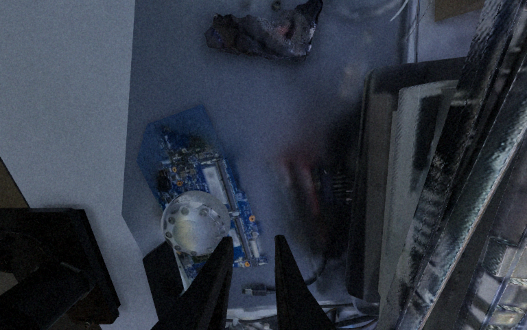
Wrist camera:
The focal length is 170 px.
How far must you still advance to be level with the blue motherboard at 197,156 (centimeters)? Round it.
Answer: roughly 12 centimeters
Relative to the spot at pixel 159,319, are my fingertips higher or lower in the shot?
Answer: higher
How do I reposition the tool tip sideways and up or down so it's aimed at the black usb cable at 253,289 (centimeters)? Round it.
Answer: left: 1 centimeter, down: 20 centimeters
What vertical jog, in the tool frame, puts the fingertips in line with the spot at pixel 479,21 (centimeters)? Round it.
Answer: up: 10 centimeters
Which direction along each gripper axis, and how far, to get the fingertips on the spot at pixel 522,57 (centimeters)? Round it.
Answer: right: 10 centimeters, up: 9 centimeters, forward: 1 centimeter
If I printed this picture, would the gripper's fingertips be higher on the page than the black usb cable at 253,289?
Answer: yes
